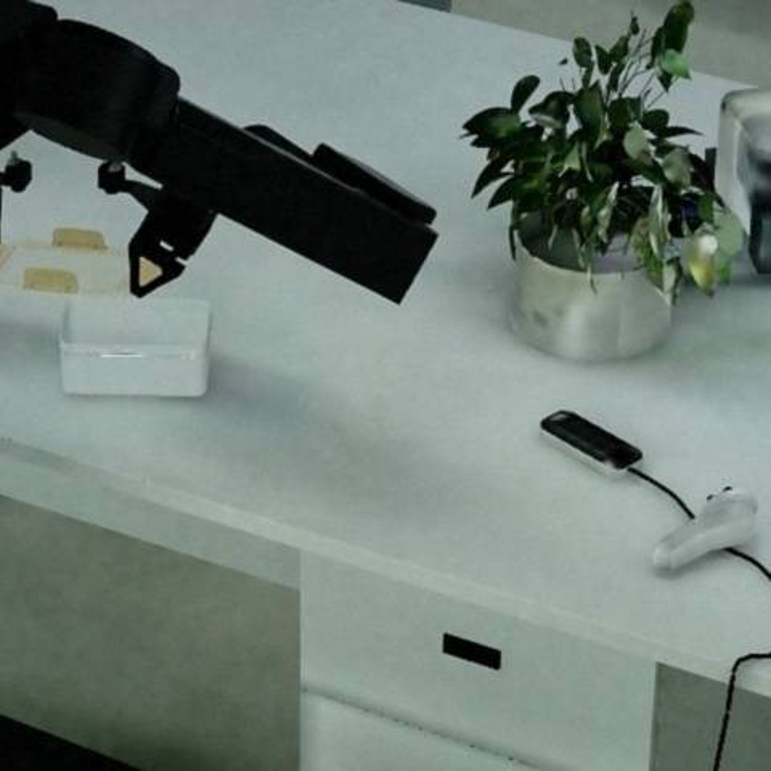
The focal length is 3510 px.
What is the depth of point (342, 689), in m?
3.852
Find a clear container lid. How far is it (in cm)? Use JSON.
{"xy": [81, 272], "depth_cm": 398.9}
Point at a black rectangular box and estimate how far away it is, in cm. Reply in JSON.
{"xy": [553, 428], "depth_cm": 388.6}
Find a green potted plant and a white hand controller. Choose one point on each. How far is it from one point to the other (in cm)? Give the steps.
Green potted plant: pixel (595, 249), depth ≈ 409.4 cm
White hand controller: pixel (730, 513), depth ≈ 368.9 cm
Difference across the image ≈ 31.0 cm
Depth difference = 409.4 - 368.9 = 40.5 cm
Distance = sqrt(difference across the image^2 + depth difference^2) = sqrt(31.0^2 + 40.5^2) = 51.0 cm
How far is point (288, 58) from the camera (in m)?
4.699
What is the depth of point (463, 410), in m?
3.957
